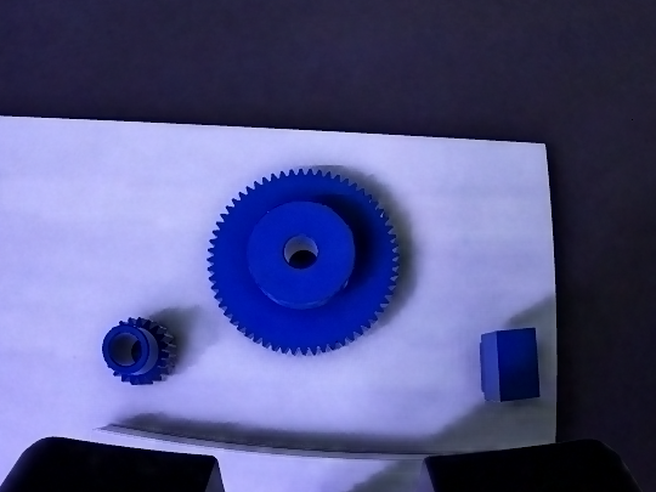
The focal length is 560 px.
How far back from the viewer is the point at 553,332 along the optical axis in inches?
7.29

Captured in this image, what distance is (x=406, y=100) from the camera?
212mm

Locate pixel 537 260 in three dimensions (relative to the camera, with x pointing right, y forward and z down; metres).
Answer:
(0.074, 0.191, 0.007)

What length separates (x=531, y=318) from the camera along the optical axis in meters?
0.186

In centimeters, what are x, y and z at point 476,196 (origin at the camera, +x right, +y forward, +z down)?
(5.3, 19.7, -1.7)

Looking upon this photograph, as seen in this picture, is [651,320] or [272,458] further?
[651,320]

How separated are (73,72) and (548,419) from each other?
9.05 inches

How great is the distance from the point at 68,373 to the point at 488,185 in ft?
0.538

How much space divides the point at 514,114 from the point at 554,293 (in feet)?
0.239

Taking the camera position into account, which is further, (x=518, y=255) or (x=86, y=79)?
(x=86, y=79)

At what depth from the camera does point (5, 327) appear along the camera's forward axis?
184mm

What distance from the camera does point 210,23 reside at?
0.220m

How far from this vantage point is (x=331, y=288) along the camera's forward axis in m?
0.168

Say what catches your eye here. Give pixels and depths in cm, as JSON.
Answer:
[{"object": "small blue gear", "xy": [151, 371], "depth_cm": 17.2}]

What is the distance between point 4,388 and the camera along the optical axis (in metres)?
0.179

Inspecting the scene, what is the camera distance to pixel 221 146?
7.89 inches

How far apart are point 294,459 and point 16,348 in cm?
10.7

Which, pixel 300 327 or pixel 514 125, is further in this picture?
pixel 514 125
